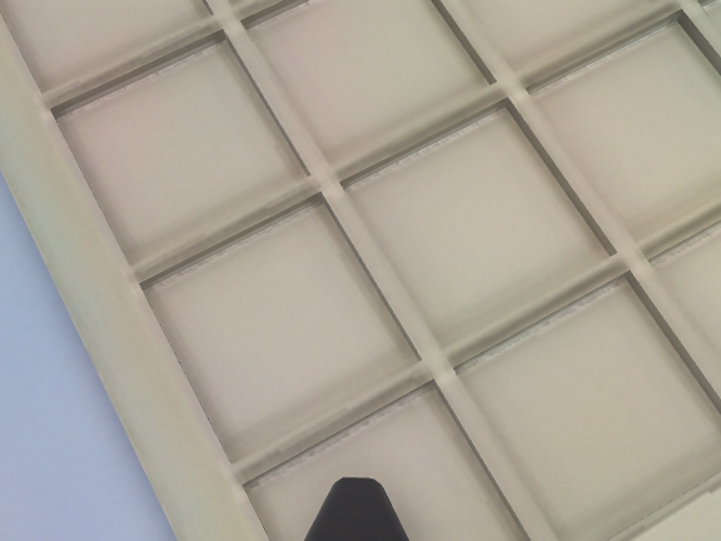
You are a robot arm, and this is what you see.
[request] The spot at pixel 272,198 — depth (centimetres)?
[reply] approximately 13.1 cm
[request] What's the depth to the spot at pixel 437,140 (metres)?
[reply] approximately 0.137 m
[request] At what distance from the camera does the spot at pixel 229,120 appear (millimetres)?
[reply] approximately 139 mm
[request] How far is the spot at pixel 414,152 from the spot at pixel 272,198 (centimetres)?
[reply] approximately 2.1 cm
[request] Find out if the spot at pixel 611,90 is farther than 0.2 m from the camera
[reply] no
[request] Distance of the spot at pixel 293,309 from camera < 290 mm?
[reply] yes
